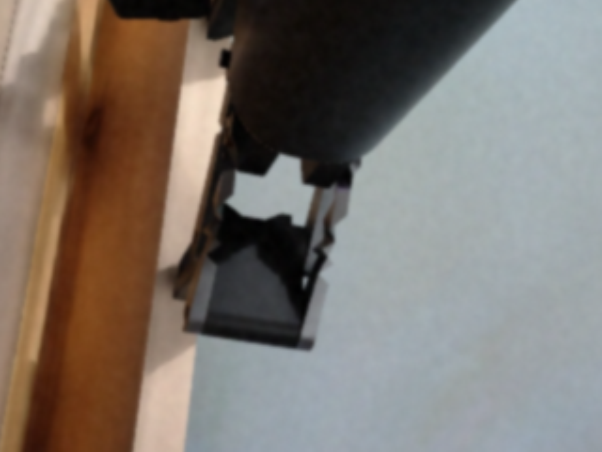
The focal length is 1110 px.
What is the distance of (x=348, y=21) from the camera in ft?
0.65

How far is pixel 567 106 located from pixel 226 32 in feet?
0.50

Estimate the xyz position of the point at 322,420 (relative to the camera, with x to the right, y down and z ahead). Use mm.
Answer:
(8, 69, 394)

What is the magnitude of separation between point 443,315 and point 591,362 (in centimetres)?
5.7

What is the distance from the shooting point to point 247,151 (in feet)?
0.86

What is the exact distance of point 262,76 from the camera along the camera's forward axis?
0.23 metres

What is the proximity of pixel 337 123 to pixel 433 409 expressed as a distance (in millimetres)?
191

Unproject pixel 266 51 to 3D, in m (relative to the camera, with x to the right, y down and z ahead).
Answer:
(-0.007, -0.035, 0.225)

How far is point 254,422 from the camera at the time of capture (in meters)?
0.39

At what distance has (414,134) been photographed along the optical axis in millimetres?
439

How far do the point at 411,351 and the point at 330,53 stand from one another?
216 mm

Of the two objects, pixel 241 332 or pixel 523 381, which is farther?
pixel 523 381

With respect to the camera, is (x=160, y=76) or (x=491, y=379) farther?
(x=491, y=379)

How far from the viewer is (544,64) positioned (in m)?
0.46

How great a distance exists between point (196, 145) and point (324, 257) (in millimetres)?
100

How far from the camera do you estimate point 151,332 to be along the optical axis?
0.33 m

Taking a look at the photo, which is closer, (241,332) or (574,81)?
(241,332)

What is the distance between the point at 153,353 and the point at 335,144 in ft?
0.39

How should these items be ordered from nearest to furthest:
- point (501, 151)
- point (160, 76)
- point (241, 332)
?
point (241, 332) → point (160, 76) → point (501, 151)

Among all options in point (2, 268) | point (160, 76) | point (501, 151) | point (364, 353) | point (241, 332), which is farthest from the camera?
point (501, 151)

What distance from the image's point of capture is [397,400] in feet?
1.31

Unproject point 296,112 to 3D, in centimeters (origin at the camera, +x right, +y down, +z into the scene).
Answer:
(-0.1, -2.4, 23.2)

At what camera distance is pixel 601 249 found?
0.43 meters
